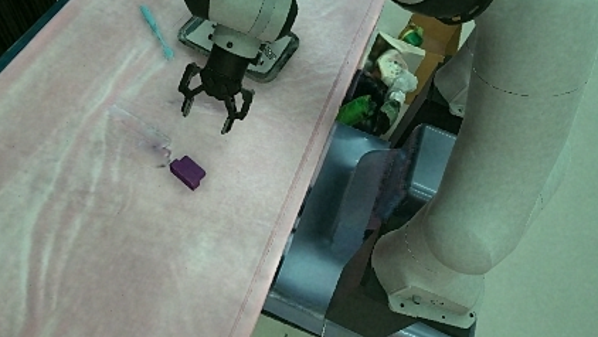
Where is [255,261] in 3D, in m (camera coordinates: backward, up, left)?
(-0.849, -0.171, 0.080)

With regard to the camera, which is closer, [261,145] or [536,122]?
[536,122]

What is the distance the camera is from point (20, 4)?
1362 mm

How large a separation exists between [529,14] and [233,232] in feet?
2.09

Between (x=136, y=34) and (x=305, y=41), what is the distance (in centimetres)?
40.1

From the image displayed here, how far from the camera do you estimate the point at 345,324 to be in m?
1.12

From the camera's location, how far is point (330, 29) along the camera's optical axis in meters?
1.17

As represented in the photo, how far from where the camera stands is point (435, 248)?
538 millimetres

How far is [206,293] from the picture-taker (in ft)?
2.65

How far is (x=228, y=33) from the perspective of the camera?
0.80 meters

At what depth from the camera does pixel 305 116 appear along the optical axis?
1.02 meters

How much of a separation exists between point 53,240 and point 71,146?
191 millimetres

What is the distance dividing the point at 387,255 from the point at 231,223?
0.978 feet

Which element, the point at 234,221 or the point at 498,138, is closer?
the point at 498,138

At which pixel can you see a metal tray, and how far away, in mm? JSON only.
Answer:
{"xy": [288, 53], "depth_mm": 1079}

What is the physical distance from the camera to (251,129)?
98.2 centimetres

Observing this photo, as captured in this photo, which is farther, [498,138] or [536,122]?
[498,138]

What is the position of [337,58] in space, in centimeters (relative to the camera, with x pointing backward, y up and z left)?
(-112.0, 27.4, -9.7)

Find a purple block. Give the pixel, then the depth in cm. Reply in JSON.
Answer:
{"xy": [186, 174], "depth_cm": 87.3}
